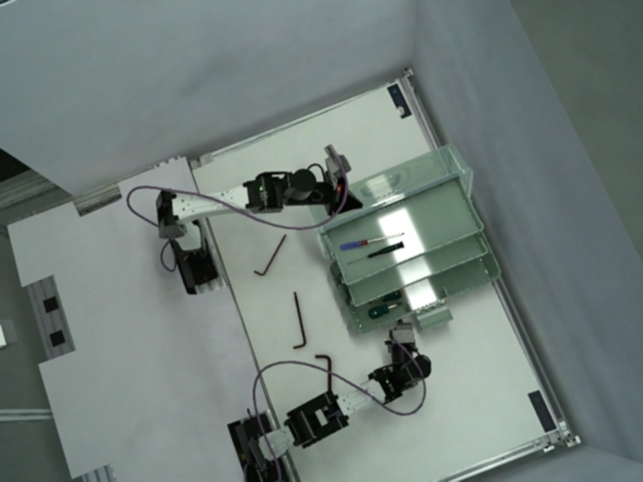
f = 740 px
<question>What's the extra depth of pixel (x=541, y=409) beyond pixel (x=318, y=407)?</question>
<answer>Roughly 32 centimeters</answer>
<question>What's the range from the camera to the pale green toolbox at pixel (x=408, y=192)?</question>
<answer>Roughly 185 centimeters</answer>
<question>Can you estimate how far pixel (x=453, y=285) is from the pale green toolbox at pixel (x=408, y=192)?</question>
<answer>Roughly 40 centimeters</answer>
